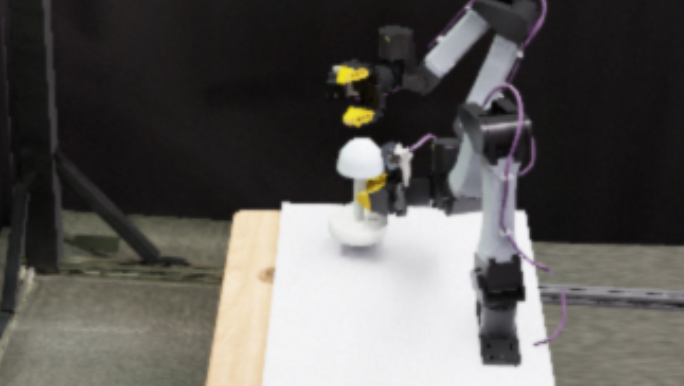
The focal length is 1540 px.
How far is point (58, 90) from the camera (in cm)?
409.7
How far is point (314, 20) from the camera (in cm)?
396.2
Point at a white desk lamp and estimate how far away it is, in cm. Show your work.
Position in the image: (352, 219)
Opposite edges: (358, 138), (358, 245)
Apparent size = 245 − 138 = 107 px
Physical size ≈ 20.8 cm
Depth = focal length × physical size / apparent size = 1540 × 20.8 / 107 = 299.4 cm
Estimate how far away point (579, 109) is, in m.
4.037
